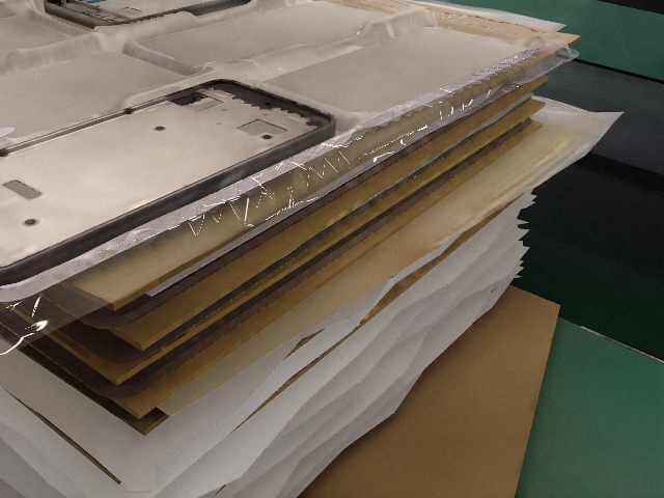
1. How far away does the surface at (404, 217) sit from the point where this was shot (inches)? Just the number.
15.7
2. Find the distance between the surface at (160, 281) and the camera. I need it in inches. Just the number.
9.1
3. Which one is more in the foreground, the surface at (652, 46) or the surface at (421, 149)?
surface at (421, 149)
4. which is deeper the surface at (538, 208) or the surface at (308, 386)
surface at (538, 208)
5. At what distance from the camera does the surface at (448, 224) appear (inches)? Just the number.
16.1
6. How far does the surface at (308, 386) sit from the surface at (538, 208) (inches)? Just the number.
18.0
